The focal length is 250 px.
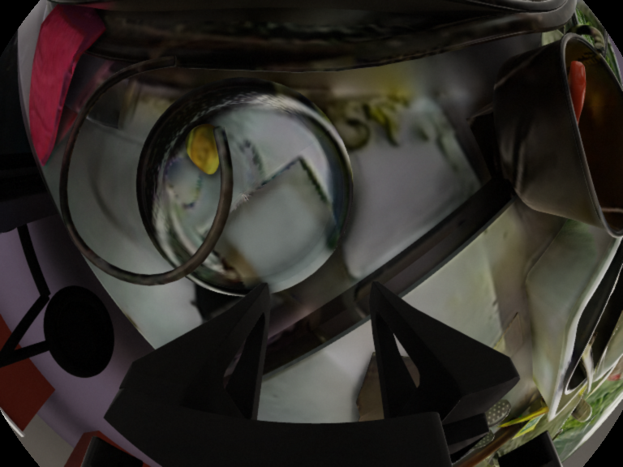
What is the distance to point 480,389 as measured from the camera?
3.5 centimetres

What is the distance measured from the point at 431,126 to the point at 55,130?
0.341 metres

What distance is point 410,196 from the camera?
18.2 centimetres

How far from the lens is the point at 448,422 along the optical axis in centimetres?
4.4

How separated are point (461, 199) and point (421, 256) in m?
0.071

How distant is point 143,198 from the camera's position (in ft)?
0.472

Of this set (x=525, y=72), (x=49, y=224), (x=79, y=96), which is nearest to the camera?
(x=525, y=72)

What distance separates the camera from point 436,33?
0.088 meters

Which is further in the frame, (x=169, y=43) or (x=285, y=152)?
(x=285, y=152)

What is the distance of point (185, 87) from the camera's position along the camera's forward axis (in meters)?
0.150

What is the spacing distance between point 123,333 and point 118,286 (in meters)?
1.367

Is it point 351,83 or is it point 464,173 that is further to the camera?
point 464,173

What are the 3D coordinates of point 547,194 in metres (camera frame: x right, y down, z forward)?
(0.164, -0.027, 0.114)

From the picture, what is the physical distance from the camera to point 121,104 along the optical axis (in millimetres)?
140

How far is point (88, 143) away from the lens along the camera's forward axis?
0.151m

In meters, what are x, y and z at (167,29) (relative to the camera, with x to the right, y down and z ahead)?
(-0.090, -0.127, 0.097)

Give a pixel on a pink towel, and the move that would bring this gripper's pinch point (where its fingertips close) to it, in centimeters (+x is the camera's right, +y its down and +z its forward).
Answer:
[45, 148], offset (-28.5, -11.8, 2.2)

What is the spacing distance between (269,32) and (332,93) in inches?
2.66
